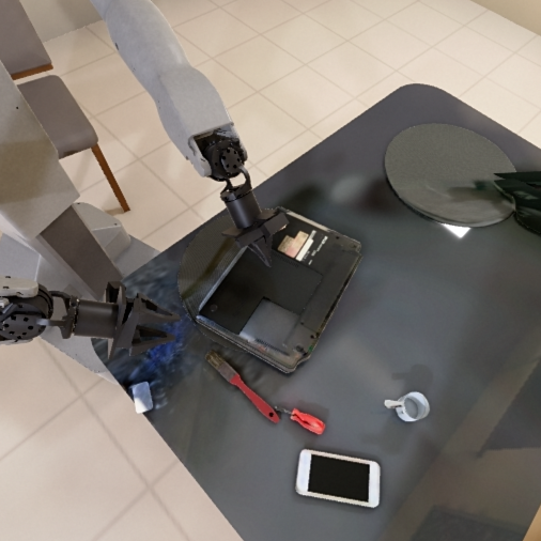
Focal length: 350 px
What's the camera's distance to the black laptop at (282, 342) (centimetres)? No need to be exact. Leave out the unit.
69

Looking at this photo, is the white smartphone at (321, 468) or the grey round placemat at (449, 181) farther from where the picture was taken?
grey round placemat

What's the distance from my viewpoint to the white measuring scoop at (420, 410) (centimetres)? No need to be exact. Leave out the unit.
66

